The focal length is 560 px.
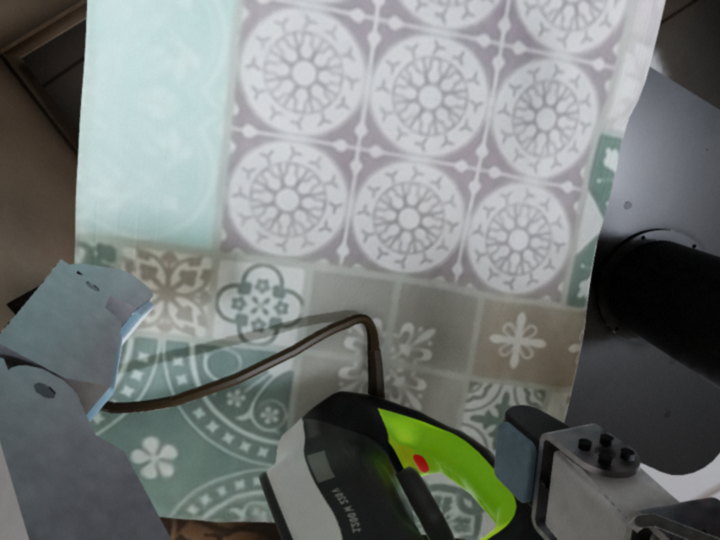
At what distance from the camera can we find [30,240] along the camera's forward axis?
812 mm

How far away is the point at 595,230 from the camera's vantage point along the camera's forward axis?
38.2 cm

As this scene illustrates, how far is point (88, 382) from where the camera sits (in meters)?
0.110

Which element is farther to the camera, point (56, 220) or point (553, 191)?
point (56, 220)

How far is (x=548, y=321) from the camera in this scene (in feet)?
1.298

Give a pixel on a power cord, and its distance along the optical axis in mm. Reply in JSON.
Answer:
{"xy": [262, 366], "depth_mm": 345}

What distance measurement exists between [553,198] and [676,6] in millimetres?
1104

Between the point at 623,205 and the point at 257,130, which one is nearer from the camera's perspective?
the point at 257,130

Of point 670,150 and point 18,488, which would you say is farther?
point 670,150

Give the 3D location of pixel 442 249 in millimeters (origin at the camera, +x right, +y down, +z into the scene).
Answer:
(56, -14, 378)

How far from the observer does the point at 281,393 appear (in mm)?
396

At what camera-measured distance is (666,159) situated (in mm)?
858

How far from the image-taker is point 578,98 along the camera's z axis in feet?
1.181

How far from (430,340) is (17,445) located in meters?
0.328

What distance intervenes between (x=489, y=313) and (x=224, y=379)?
18.4 cm

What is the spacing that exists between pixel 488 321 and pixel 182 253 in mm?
212

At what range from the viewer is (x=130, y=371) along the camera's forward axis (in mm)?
385

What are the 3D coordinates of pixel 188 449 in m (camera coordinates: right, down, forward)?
(-0.122, 0.128, 0.403)
